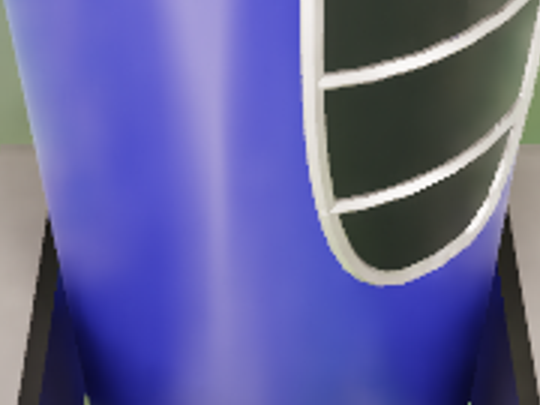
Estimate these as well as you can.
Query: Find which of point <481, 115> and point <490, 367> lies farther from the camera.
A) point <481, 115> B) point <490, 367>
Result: B
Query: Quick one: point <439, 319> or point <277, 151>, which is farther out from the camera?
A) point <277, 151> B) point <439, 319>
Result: B
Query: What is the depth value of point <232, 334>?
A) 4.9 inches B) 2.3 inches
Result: A
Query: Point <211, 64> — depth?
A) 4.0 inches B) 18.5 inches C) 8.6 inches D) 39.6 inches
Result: A
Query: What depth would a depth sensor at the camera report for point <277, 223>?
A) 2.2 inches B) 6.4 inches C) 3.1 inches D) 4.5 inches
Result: D
